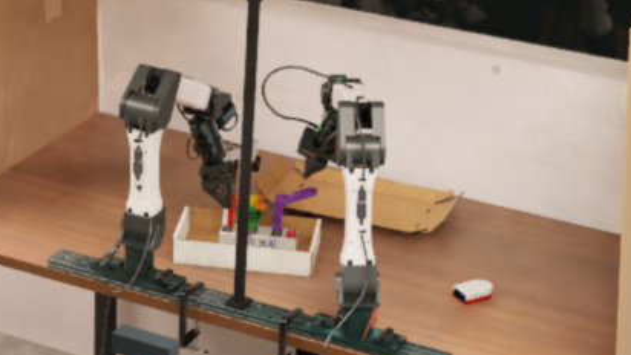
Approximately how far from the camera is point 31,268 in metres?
4.084

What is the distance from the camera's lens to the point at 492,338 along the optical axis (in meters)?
3.891

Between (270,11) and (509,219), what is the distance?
2.492 ft

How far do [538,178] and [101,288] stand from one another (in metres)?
1.070

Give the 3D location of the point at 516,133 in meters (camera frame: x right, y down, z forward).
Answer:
(0.462, -0.100, 4.395)

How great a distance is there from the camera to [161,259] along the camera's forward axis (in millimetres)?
4131

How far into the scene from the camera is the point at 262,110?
4.663 metres

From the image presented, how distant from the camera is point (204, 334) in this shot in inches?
196.38

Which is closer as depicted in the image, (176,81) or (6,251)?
(176,81)

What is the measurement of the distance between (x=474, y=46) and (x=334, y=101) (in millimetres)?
588

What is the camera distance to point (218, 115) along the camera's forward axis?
161.25 inches

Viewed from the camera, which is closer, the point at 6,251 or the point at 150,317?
the point at 6,251

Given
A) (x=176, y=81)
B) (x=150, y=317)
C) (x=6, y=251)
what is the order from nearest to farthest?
(x=176, y=81)
(x=6, y=251)
(x=150, y=317)

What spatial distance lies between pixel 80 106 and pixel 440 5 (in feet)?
3.209

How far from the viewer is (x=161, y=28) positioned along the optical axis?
4.702 metres

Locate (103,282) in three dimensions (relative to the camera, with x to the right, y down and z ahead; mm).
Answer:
(-450, 223, 4018)

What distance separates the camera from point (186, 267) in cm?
410.5

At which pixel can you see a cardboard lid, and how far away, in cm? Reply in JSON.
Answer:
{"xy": [395, 216], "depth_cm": 439.0}
